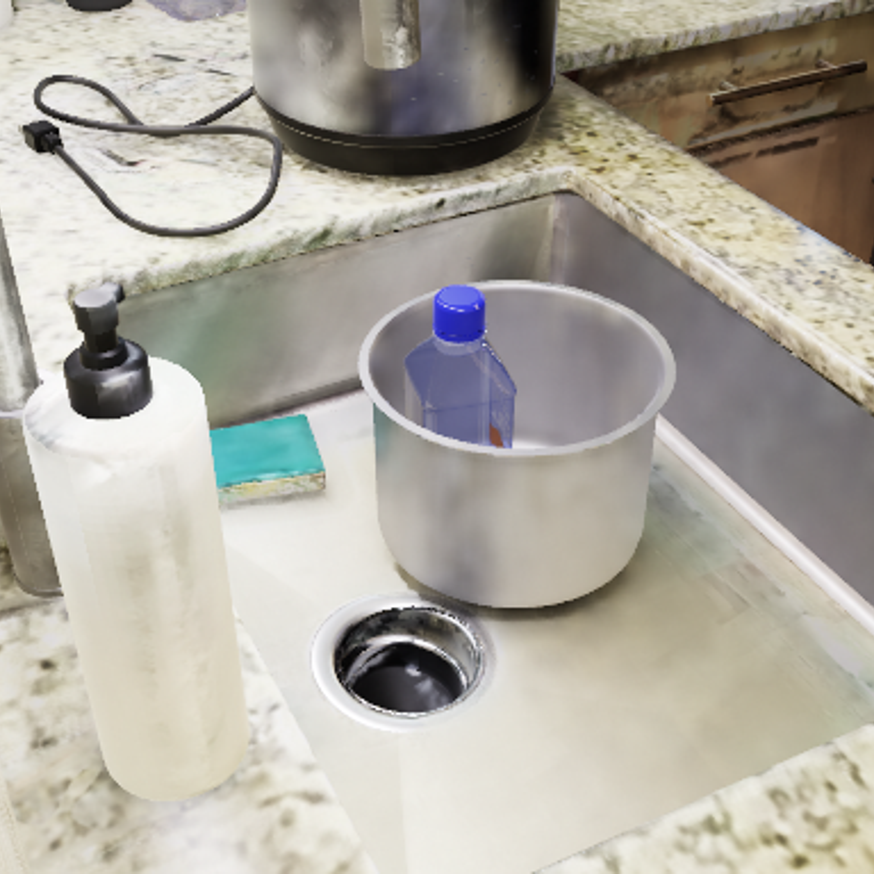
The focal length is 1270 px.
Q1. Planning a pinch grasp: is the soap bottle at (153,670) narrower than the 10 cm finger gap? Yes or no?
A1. yes

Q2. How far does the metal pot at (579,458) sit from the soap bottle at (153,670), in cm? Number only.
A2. 33.7

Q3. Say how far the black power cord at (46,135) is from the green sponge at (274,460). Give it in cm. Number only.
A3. 32.9

